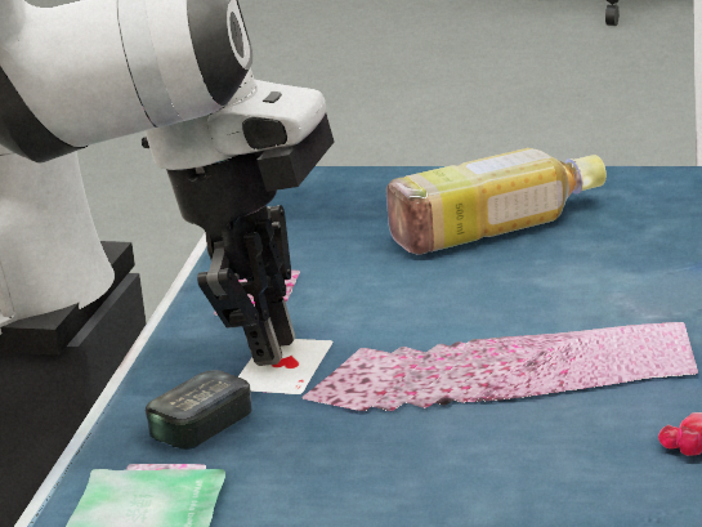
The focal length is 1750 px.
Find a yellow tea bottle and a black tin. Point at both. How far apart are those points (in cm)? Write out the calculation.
Yellow tea bottle: pixel (501, 205), depth ≈ 154.7 cm
Black tin: pixel (175, 416), depth ≈ 124.2 cm
Difference in the image plane ≈ 27.9 cm
Depth difference = 154.7 − 124.2 = 30.5 cm
Total distance = √(difference in the image plane² + depth difference²) = √(27.9² + 30.5²) = 41.3 cm
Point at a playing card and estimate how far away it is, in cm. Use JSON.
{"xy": [287, 379], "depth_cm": 133.5}
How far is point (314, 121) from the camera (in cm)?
127.8
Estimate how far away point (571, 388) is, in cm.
129.9
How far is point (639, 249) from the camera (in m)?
1.53
